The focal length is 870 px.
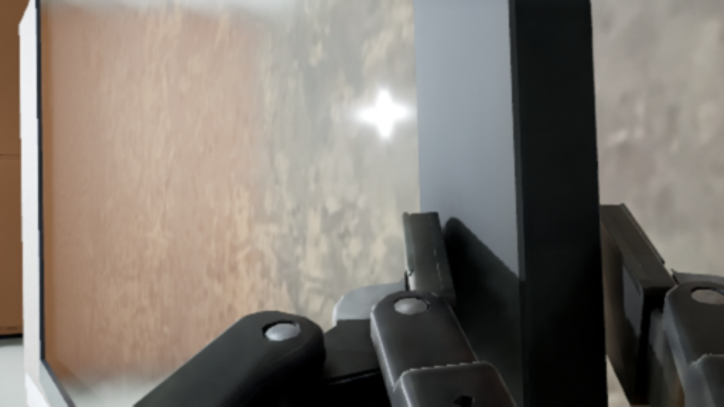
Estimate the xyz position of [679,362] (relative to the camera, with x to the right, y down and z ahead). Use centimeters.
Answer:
(4.1, 2.1, 11.3)

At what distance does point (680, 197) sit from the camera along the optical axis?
0.759 feet

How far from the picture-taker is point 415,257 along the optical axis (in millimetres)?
147

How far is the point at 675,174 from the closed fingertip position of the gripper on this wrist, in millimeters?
85

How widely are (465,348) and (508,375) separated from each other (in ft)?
0.126

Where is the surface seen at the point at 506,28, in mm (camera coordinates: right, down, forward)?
(25, -30, 148)

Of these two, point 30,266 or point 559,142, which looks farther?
point 30,266

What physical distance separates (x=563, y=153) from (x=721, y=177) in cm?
9.0

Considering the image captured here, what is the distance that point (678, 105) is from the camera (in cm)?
23.2

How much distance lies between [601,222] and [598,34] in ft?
0.391

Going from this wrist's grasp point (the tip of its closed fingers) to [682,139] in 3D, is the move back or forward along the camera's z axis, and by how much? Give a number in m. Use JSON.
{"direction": "forward", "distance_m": 0.060}

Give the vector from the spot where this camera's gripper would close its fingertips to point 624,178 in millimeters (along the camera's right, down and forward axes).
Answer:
(46, -17, 79)

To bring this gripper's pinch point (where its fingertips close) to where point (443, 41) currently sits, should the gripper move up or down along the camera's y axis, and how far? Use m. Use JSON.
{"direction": "up", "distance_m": 0.041}

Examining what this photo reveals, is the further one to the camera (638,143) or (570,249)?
(638,143)

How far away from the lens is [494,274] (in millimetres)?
152

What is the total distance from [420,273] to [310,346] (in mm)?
31

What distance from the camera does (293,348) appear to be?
11.5 cm

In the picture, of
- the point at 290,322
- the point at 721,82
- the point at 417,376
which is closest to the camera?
the point at 417,376

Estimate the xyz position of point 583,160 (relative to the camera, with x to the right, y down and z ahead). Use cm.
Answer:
(3.9, -0.7, 15.1)

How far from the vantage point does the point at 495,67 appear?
15.1 cm

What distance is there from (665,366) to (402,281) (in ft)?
0.139

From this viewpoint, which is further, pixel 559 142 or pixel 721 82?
pixel 721 82

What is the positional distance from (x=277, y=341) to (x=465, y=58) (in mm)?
70

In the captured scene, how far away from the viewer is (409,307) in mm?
123

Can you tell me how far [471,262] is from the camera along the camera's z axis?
15.9 centimetres

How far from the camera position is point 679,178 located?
232mm

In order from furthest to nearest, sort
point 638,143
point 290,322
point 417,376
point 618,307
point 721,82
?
1. point 638,143
2. point 721,82
3. point 618,307
4. point 290,322
5. point 417,376
